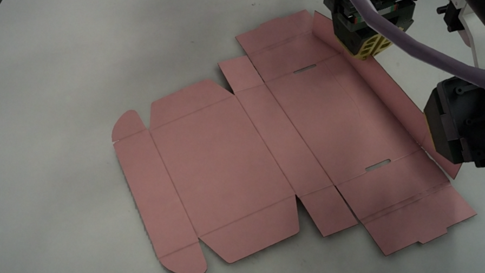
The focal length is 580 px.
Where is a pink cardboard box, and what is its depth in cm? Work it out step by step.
Position in the image: (315, 119)
Edge pixels: (140, 214), (415, 104)
Apparent span = √((415 - 140)² + (214 - 104)²) = 296 px
Real span ≈ 28.8 cm
Distance = focal length × real span / apparent span = 580 × 28.8 / 296 = 56.4 cm
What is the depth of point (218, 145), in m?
0.59
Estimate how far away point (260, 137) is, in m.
0.59
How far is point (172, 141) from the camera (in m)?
0.60
